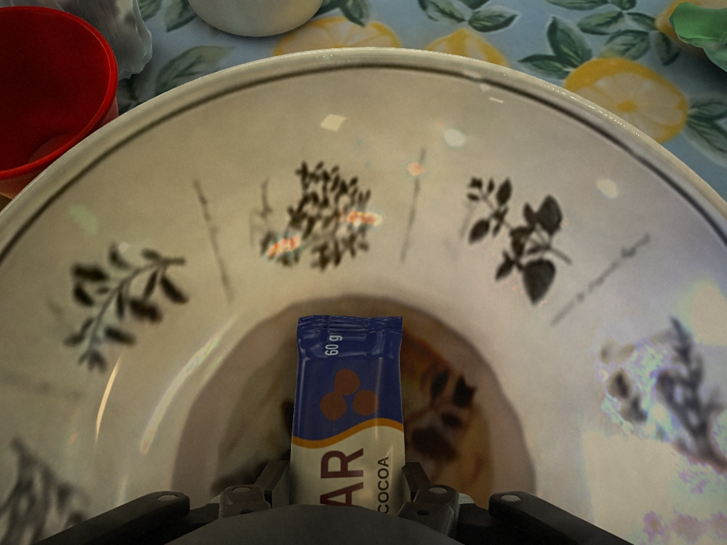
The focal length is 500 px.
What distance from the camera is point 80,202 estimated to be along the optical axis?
21.0 centimetres

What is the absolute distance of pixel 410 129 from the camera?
0.814 feet

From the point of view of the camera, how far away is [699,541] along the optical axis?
0.624 feet

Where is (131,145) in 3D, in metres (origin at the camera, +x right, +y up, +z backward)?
(-0.100, 0.054, -0.216)

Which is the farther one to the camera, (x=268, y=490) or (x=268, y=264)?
(x=268, y=264)

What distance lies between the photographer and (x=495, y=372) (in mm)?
232

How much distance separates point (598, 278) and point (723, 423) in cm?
7.5

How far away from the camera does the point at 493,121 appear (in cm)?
24.1

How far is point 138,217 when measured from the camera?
224mm

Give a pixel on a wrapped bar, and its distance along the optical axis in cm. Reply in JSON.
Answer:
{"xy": [337, 404], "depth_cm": 18.2}

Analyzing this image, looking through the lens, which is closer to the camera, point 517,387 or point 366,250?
point 517,387

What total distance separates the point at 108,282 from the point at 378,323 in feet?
0.39

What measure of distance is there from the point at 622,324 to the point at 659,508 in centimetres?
7.6

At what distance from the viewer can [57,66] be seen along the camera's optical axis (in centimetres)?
25.6

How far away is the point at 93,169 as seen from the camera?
210 millimetres

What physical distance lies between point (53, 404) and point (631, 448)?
23.7 centimetres

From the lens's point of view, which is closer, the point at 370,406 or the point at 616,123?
the point at 370,406

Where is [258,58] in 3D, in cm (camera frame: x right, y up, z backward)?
(-6.6, 13.4, -31.6)
